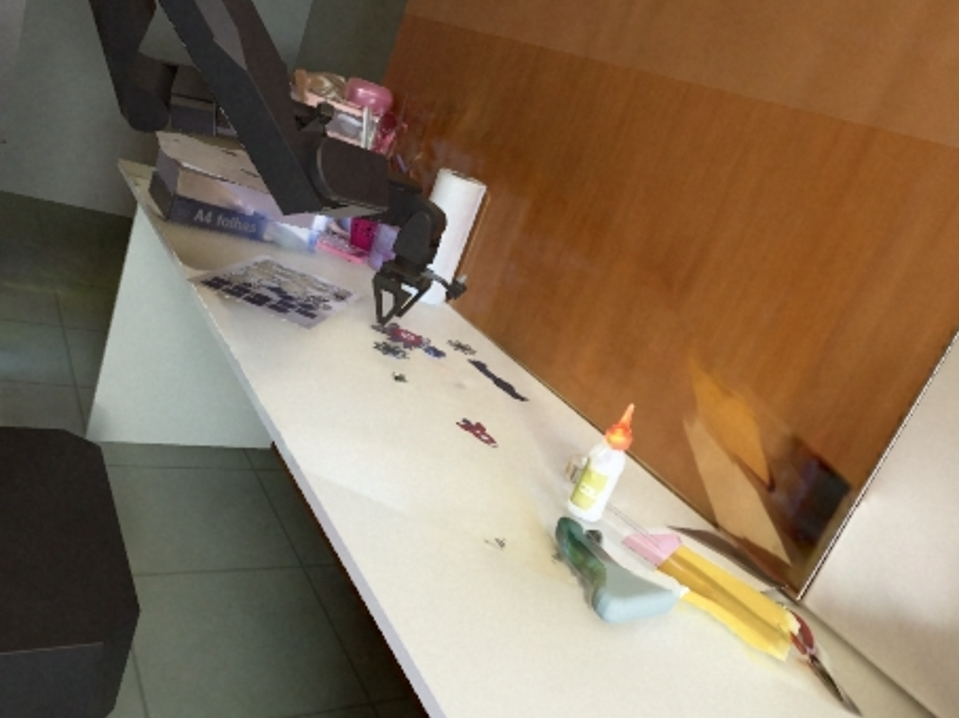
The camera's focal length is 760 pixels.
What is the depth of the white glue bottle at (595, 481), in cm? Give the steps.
Real size ~ 9.4 cm
Endpoints: (579, 519), (611, 449)
Size in pixels = sqrt((611 - 579)**2 + (519 - 449)**2) = 77 px
Depth = focal length * real size / size in pixels = 760 * 9.4 / 77 = 92.8 cm
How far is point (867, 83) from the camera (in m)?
0.937
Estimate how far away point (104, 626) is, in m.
1.138
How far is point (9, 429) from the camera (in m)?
1.494
